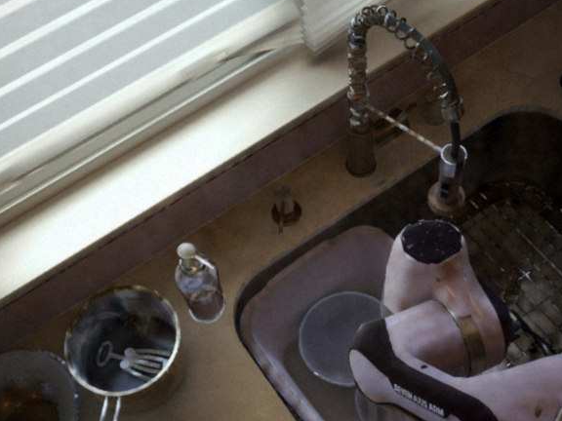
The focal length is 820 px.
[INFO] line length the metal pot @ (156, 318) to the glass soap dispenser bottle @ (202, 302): 0.11 meters
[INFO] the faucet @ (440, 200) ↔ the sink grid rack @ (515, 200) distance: 0.53 meters
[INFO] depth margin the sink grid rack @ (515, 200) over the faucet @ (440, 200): 0.47 meters
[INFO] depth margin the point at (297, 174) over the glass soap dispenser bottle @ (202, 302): 0.20 meters
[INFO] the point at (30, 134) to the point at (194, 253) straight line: 0.28 meters
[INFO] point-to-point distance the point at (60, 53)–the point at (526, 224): 1.00 meters
